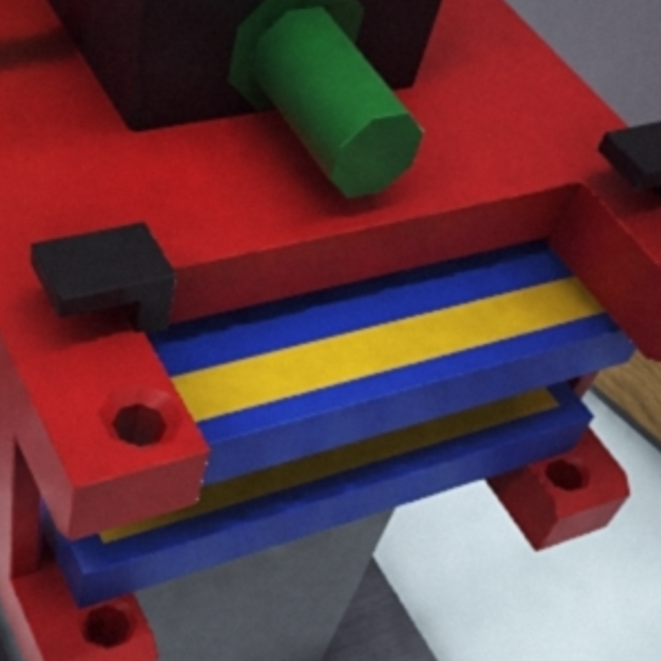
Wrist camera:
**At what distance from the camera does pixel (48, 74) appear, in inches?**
8.2 inches.

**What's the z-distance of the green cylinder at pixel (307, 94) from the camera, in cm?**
19.2 centimeters.

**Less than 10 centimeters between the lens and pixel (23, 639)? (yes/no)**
No.

